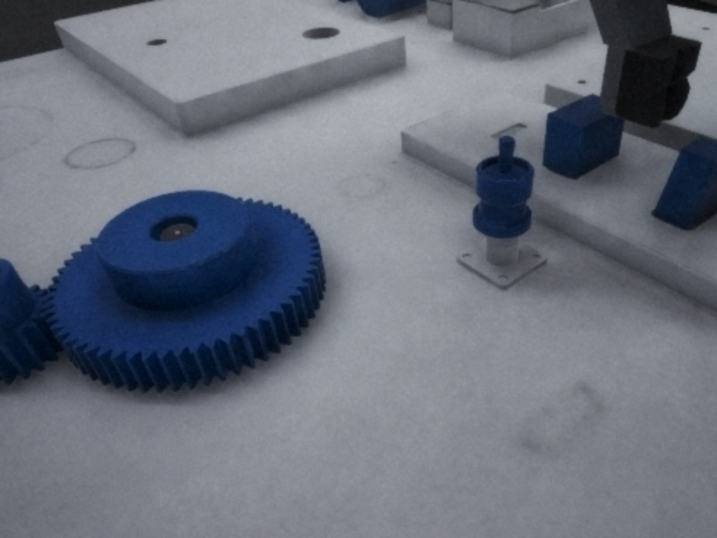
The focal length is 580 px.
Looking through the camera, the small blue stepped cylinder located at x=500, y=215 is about 133 millimeters away.
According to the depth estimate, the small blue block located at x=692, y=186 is 133 millimeters from the camera.
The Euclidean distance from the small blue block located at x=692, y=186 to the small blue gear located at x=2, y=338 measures 158 millimeters.
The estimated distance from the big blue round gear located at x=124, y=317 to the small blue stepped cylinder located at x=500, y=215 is 86 millimeters.
